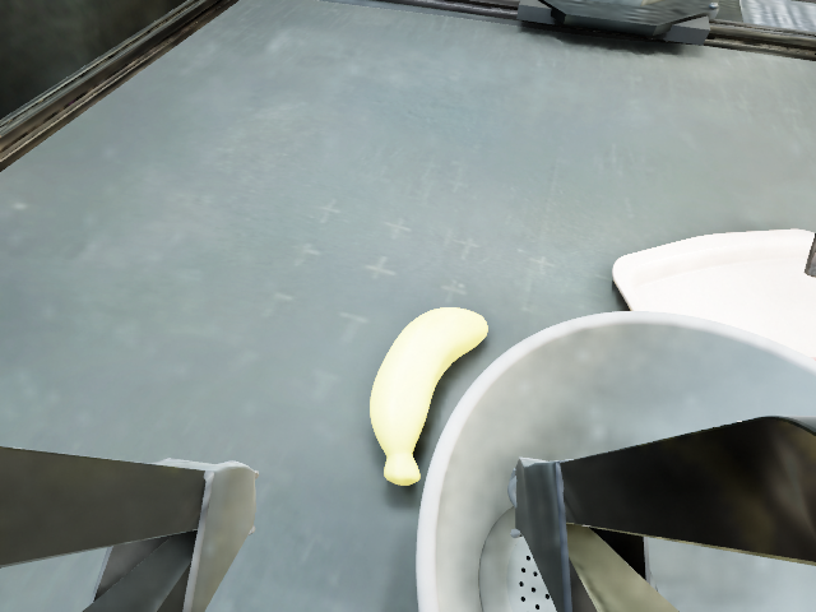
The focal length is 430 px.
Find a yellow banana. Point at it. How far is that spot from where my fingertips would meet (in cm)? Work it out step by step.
Where the fingertips would meet: at (385, 481), depth: about 10.1 cm
Yellow banana: at (408, 370), depth: about 19.7 cm
Ahead = object depth - fingertip depth = 19.7 - 10.1 = 9.6 cm
Right of the fingertips: about 0.5 cm
Down from the fingertips: about -1.1 cm
Distance = sqrt(ahead^2 + right^2 + down^2) = sqrt(9.6^2 + 0.5^2 + (-1.1)^2) = 9.7 cm
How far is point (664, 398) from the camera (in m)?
0.144
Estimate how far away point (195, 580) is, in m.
0.070
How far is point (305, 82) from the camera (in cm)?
40.9
